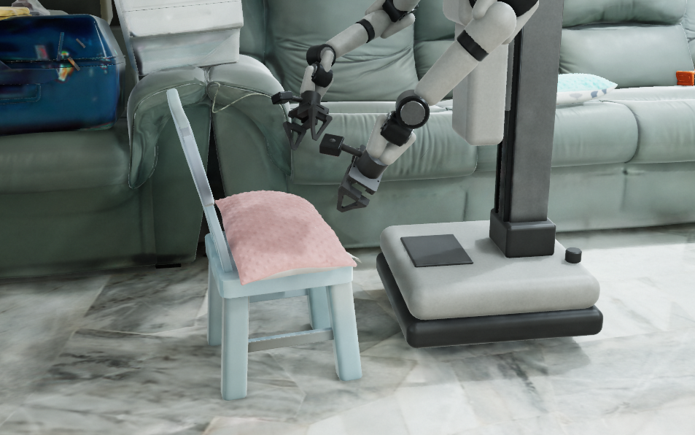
closer one? the light blue chair located at (233, 303) / the mint pillow located at (582, 84)
A. the light blue chair B. the mint pillow
=> A
Find the distance between the suitcase located at (63, 81) and the camera.
A. 57.1 feet B. 14.6 feet C. 28.8 feet D. 7.4 feet
=> D
Range to the pink pillow located at (278, 237)?
A. 1.3 feet B. 5.6 feet C. 2.7 feet D. 0.6 feet
=> B
Does the spot at pixel (454, 171) or the spot at pixel (491, 135) sit farther from the camera?
A. the spot at pixel (454, 171) B. the spot at pixel (491, 135)
=> A
